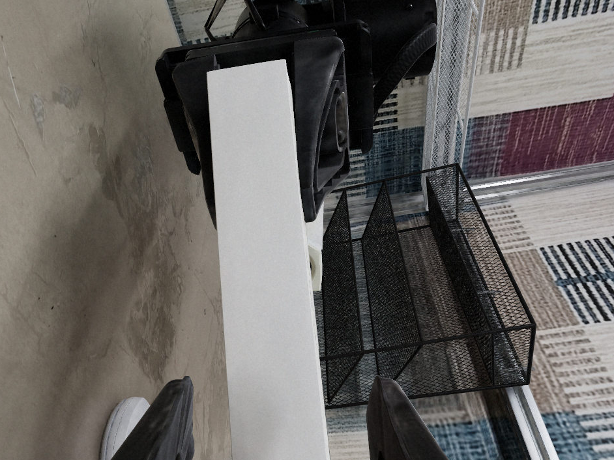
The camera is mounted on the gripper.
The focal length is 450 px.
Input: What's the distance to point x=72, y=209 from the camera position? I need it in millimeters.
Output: Point x=72, y=209 sits about 289 mm away.
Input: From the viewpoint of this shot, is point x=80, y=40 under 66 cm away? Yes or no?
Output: Yes
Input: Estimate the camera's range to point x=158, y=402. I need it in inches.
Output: It's 3.5 in away.
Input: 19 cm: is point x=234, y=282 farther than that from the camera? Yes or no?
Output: No
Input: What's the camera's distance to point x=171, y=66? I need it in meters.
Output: That's 0.217 m.
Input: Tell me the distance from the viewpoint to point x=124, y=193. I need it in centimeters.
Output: It's about 36.9 cm away.
